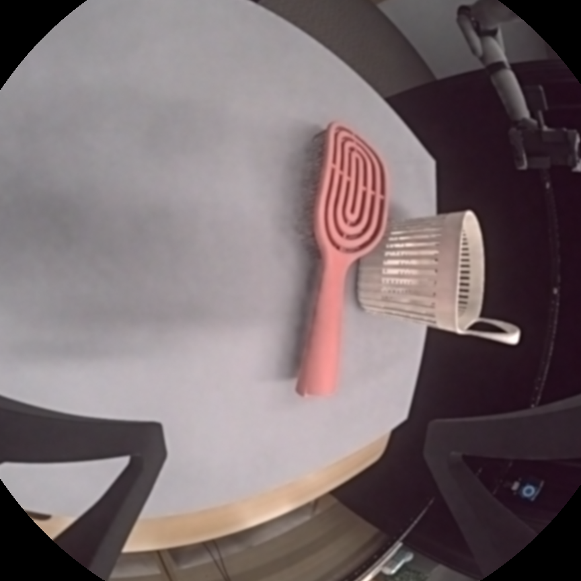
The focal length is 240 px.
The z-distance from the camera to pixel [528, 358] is 69.8 cm.
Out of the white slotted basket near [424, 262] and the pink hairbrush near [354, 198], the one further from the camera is the white slotted basket.
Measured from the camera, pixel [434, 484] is 75.2 cm away.
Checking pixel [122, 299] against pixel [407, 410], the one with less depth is pixel [122, 299].
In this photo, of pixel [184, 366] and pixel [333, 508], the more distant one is pixel [333, 508].
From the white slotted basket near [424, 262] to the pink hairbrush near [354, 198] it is 19.1 cm.
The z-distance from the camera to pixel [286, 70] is 15.8 cm.
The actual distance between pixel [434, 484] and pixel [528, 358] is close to 74.6 cm.
